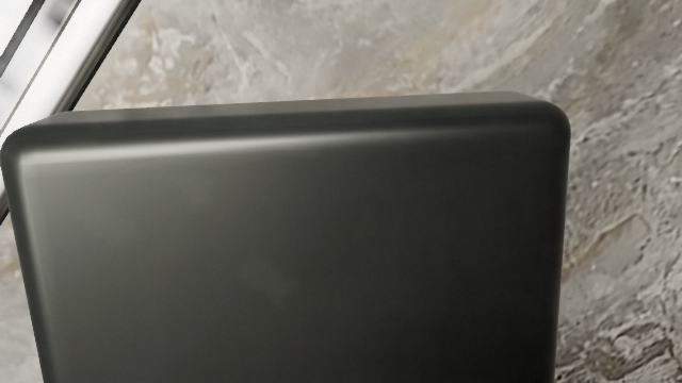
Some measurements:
Q: From the camera, how far is the spot at pixel 566,67? Report lengths in centimetres. Roughly is fine.
A: Estimated at 18 centimetres.
Q: Camera-to-spot at pixel 85,288 range? Report lengths in centimetres. Roughly is fine.
A: It's roughly 7 centimetres from the lens.
Q: how far away is the spot at pixel 566,67 from the spot at pixel 551,325
Report lengths in centimetres. Roughly is fine.
A: Roughly 12 centimetres.
Q: Which is nearer to the camera, would you say: the spot at pixel 630,64 or the spot at pixel 157,357?
A: Looks like the spot at pixel 157,357.
Q: At what distance from the camera does the spot at pixel 268,189 appear? Report lengths in centimetres. Roughly is fine.
A: It's about 7 centimetres away.
Q: Give me the range from the camera to the spot at pixel 180,110. Report lengths in centimetres. Roughly is fine.
A: It's about 8 centimetres away.
Q: What distance separates the spot at pixel 551,325 from the camera? Report lengths in centimetres. Roughly is fine.
A: It's 8 centimetres away.
Q: I'd like to know the distance between the spot at pixel 268,189 and the spot at pixel 630,64. Report lengths in centimetres. Roughly is fine.
A: Roughly 15 centimetres in a straight line.
